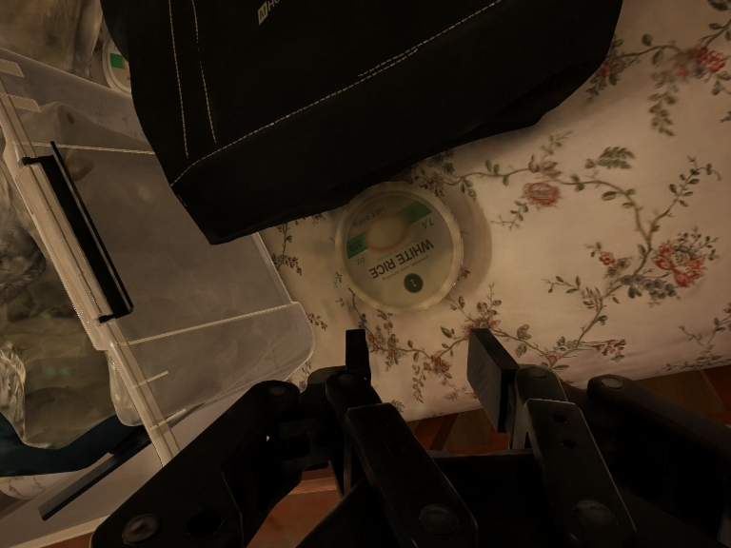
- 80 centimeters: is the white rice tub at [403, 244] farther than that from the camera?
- no
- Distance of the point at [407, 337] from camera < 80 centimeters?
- yes
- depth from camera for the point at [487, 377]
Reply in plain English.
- The camera is 14.9 centimeters from the point at [487, 377].
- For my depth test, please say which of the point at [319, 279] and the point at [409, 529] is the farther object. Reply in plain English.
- The point at [319, 279], by depth.
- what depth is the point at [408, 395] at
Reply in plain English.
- It's 49.0 centimeters away.
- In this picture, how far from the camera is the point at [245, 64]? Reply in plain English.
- About 34.2 centimeters from the camera.
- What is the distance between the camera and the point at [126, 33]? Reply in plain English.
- It's roughly 40.7 centimeters from the lens.
